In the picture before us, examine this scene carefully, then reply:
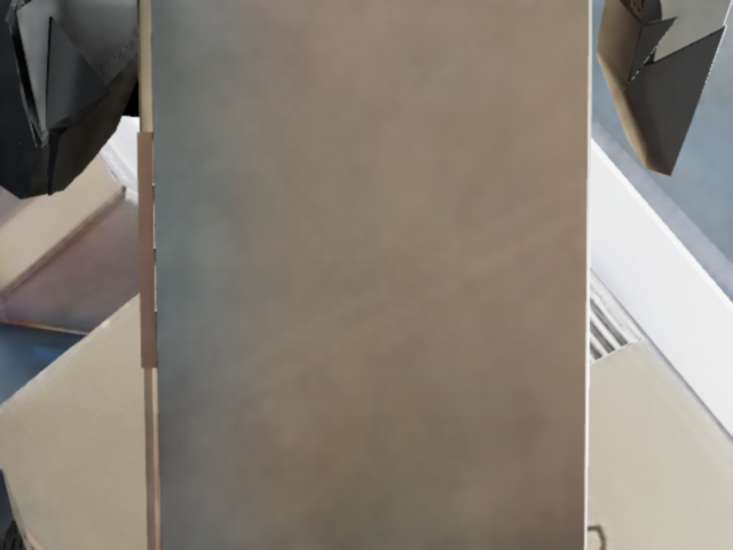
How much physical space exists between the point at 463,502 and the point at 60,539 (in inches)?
12.88

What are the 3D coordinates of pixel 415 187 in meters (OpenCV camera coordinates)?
(0.006, -0.012, 0.092)

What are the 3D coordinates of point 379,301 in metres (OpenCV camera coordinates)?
(0.002, 0.004, 0.093)

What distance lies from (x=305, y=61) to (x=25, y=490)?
13.38 inches

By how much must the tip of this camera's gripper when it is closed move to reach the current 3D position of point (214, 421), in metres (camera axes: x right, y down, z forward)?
(-0.025, -0.010, -0.034)

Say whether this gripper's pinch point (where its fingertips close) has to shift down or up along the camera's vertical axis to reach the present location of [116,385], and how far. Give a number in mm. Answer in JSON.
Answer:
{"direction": "down", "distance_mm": 26}

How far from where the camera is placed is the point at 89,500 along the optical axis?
353 mm

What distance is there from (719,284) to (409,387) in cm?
103.4

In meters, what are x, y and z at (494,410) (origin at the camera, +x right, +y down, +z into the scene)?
(0.017, 0.018, 0.093)

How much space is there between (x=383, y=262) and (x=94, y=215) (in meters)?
0.406

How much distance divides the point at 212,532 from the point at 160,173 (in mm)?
50

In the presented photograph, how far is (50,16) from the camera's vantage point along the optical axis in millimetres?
93

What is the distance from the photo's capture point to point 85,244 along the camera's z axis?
1.549 ft

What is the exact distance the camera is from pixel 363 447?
9.4cm

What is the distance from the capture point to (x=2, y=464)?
355mm

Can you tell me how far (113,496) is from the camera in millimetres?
353

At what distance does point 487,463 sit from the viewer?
3.68 inches

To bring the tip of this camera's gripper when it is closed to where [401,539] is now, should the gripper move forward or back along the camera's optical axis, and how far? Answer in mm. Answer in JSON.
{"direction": "back", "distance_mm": 34}

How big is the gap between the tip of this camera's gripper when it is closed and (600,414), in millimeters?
244

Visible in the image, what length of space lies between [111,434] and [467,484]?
30.1 centimetres

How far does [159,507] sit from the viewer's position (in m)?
0.096

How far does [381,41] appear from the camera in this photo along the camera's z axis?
9.2cm
